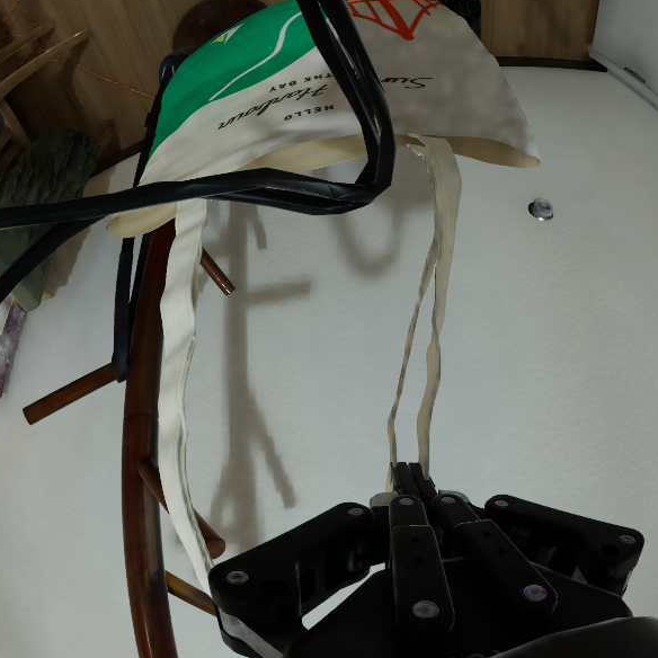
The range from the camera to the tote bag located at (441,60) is twenty-six centimetres.
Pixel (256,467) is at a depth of fifty centimetres.
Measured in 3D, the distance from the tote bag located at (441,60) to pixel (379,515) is thirty-six centimetres.
